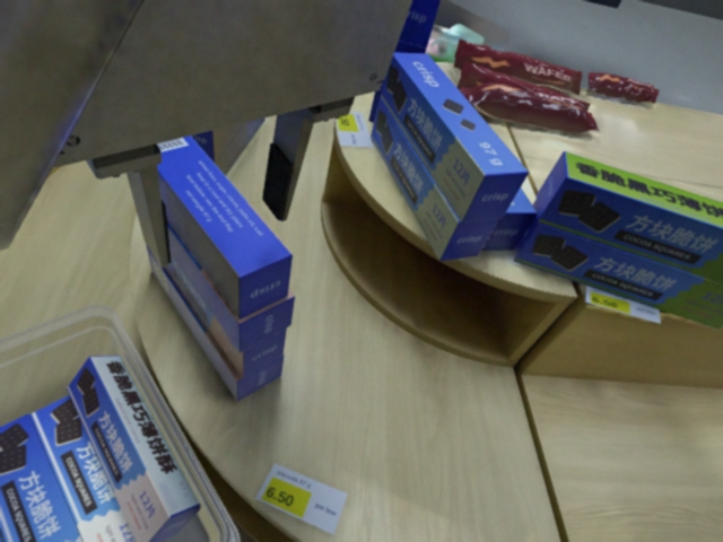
Let me know whether point (49,496) is farther from the camera than 33 cm. Reply YES or NO.
YES
Let me know whether point (472,382) is farther from the camera than 98 cm. Reply YES or NO.
NO
Let me know whether point (146,106) is farther from the camera than 41 cm. Reply YES or NO.
NO
Let me know whether point (19,504) is farther from the camera than 21 cm. Reply YES or NO.
YES
Let me know whether point (92,398) is farther from the camera than 27 cm. Reply YES or NO.
YES
Let me know whether point (153,286) is farther from the camera than 40 cm. Reply YES or NO.
YES
Compute the depth of point (310,20) in camera coordinates.
18.5 cm
